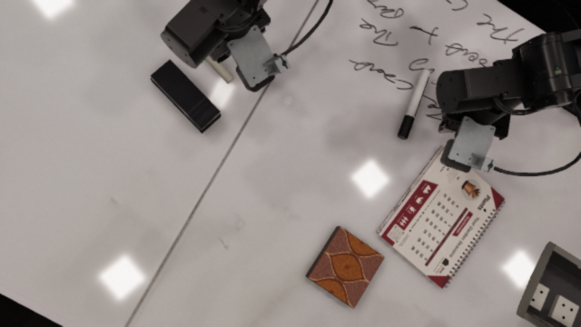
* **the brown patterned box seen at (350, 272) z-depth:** 79.8 cm
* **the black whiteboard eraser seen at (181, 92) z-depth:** 76.7 cm
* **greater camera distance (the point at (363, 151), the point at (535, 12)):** the point at (535, 12)
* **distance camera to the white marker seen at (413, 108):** 85.7 cm
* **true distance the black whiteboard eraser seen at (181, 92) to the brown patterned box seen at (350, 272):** 41.4 cm
